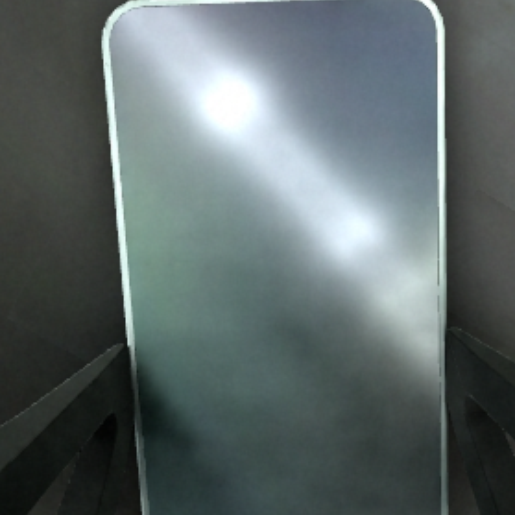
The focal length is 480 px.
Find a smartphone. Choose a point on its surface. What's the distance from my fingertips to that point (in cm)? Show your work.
Where the fingertips would meet: pixel (288, 356), depth ≈ 11.3 cm
Smartphone: pixel (246, 379), depth ≈ 11.0 cm
Ahead = object depth - fingertip depth = 11.0 - 11.3 = -0.3 cm
Right of the fingertips ≈ -1.0 cm
Down from the fingertips ≈ 0.4 cm
Distance = √(ahead² + right² + down²) = √((-0.3)² + (-1.0)² + 0.4²) = 1.1 cm
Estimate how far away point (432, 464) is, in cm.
11.3
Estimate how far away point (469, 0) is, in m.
0.116
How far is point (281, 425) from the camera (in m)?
0.111
